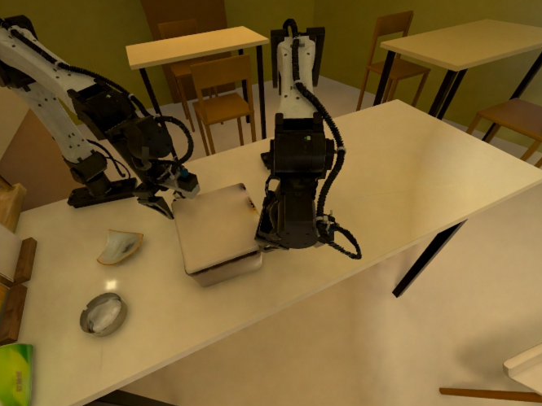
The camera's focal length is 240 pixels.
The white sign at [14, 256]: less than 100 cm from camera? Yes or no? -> yes
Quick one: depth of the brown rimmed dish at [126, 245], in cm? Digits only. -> 63
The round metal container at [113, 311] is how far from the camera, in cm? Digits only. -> 51
